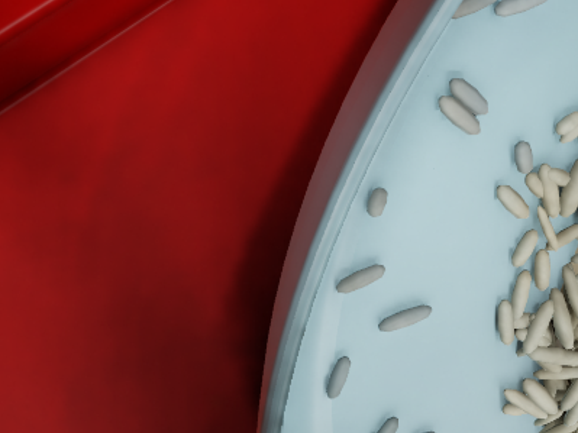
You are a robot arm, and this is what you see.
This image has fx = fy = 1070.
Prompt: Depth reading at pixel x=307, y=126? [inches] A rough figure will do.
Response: 4 inches

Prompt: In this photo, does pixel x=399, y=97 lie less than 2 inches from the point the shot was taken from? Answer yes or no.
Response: no

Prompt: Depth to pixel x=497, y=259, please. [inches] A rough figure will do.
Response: 5 inches

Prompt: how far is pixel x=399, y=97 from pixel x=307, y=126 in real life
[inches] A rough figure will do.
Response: 1 inch

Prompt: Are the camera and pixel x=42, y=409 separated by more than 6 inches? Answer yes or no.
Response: no

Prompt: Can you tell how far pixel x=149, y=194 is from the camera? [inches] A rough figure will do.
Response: 4 inches

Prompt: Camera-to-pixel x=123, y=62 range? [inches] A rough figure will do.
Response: 4 inches

